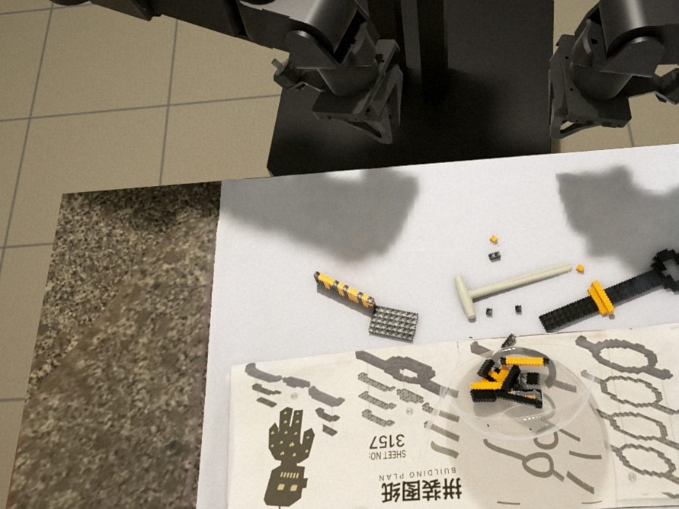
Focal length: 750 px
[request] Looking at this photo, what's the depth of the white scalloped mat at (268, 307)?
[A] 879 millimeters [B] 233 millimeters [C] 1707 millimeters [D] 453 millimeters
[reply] [A]
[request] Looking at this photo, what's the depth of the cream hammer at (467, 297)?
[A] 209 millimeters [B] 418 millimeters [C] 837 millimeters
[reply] [C]
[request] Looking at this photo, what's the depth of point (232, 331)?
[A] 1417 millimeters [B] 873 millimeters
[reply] [B]
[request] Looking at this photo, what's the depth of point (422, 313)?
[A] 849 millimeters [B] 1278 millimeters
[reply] [A]
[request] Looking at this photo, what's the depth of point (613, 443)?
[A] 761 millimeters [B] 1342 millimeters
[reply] [A]
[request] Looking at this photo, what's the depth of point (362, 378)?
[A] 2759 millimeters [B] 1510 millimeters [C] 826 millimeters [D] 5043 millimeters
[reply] [C]
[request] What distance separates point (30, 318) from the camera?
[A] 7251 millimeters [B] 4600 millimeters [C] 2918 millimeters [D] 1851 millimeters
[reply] [D]
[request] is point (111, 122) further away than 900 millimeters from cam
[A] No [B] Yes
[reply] [B]
